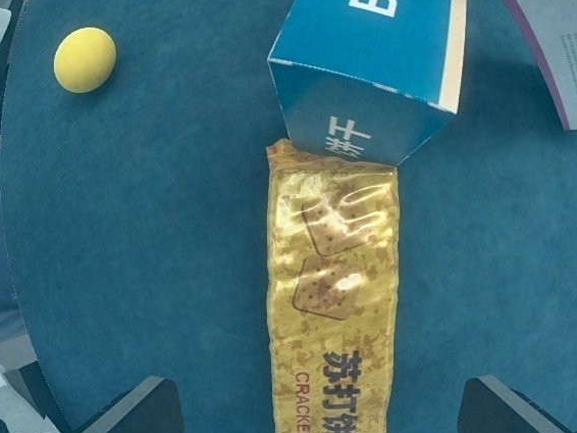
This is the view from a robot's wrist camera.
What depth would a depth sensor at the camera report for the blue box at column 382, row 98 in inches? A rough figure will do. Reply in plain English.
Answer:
The blue box at column 382, row 98 appears at a camera distance of 3 inches.
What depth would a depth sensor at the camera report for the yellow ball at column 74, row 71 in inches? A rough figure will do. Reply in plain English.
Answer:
The yellow ball at column 74, row 71 appears at a camera distance of 5 inches.
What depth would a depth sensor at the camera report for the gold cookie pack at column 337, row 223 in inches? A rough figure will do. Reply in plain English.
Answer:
The gold cookie pack at column 337, row 223 appears at a camera distance of 5 inches.
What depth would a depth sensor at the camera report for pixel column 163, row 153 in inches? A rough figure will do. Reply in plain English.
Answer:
Pixel column 163, row 153 appears at a camera distance of 6 inches.
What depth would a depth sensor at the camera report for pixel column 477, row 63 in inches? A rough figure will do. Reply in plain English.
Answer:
Pixel column 477, row 63 appears at a camera distance of 6 inches.
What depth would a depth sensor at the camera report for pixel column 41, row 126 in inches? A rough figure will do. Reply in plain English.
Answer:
Pixel column 41, row 126 appears at a camera distance of 7 inches.
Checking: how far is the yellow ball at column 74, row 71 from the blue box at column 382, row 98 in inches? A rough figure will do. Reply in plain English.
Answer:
From the yellow ball at column 74, row 71 to the blue box at column 382, row 98 it is 8 inches.
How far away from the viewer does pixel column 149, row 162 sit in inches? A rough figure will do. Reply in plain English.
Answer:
Relative to the camera, pixel column 149, row 162 sits at a depth of 7 inches.
